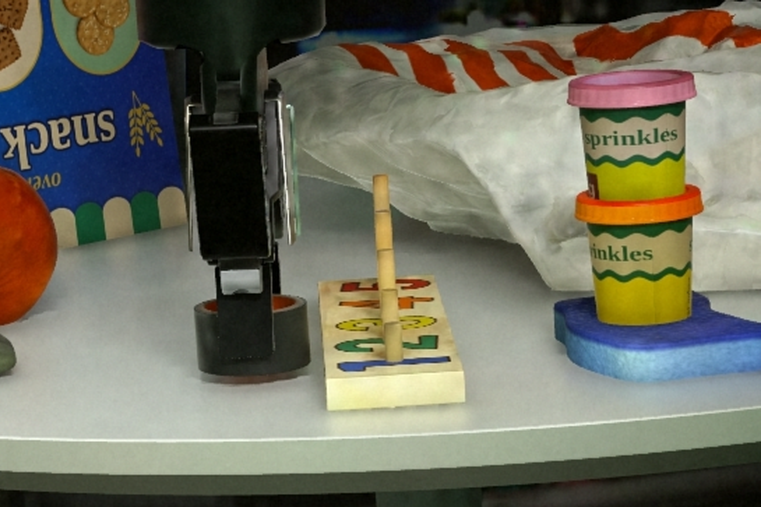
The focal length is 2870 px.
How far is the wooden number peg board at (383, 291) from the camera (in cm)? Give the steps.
Physical size ≈ 5.3 cm
Edges: (318, 297), (437, 287)
Size in pixels = √((437 − 318)² + (297 − 287)²) = 119 px
Depth = focal length × physical size ÷ size in pixels = 2870 × 5.3 ÷ 119 = 127.8 cm
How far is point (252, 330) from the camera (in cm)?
113.8
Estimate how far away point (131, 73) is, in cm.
155.9
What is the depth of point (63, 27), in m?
1.52
